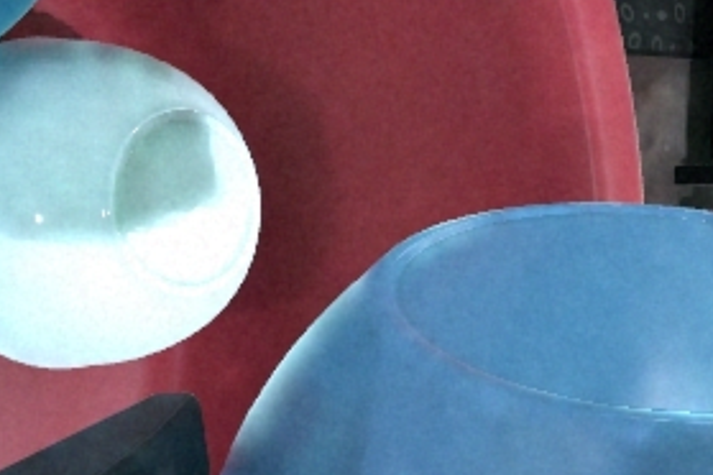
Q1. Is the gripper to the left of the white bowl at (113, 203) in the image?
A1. no

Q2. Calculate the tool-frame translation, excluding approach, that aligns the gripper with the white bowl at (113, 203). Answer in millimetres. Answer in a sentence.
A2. Shift 94 millimeters to the left and 16 millimeters down.

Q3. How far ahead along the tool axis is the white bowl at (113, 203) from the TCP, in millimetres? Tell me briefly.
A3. 127 millimeters more.

